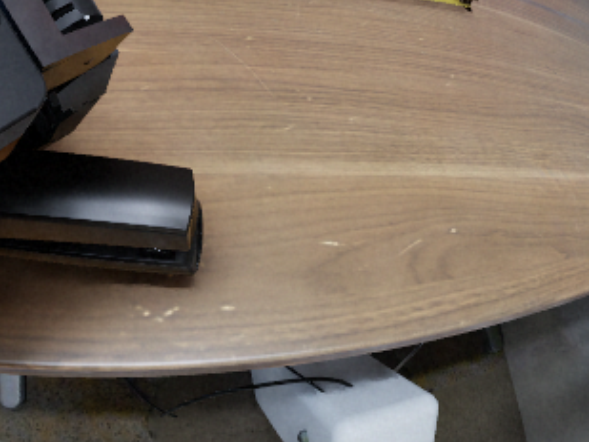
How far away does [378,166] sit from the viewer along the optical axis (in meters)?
0.285

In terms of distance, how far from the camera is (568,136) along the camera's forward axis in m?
0.399

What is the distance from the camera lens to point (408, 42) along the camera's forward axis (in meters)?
0.382

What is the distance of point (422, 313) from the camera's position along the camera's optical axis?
239mm

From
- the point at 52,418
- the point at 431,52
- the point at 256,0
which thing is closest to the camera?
the point at 256,0

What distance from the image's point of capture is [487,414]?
1.154m

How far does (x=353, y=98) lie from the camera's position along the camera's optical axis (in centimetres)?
31.3

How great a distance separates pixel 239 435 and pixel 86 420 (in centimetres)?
36.1

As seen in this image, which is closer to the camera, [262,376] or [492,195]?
[492,195]

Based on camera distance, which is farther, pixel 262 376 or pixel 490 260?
pixel 262 376

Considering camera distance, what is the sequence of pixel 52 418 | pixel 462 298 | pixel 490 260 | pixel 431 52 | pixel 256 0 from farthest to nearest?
pixel 52 418 → pixel 431 52 → pixel 256 0 → pixel 490 260 → pixel 462 298

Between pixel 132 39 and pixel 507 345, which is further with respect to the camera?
pixel 507 345

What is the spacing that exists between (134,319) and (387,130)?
216 mm

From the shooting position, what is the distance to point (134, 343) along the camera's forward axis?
0.607 ft

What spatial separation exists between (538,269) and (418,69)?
201 mm

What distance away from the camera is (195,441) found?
91.1 cm

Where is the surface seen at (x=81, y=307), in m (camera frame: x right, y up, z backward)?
(-0.100, -0.043, -0.184)

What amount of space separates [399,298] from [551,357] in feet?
3.845

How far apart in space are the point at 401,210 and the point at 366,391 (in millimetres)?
518

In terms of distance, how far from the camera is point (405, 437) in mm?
626

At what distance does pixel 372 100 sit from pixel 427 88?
6.8 cm

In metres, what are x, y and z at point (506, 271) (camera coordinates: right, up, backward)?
(0.147, -0.037, -0.274)

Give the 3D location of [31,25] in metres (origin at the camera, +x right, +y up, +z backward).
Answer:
(-0.056, 0.041, -0.072)
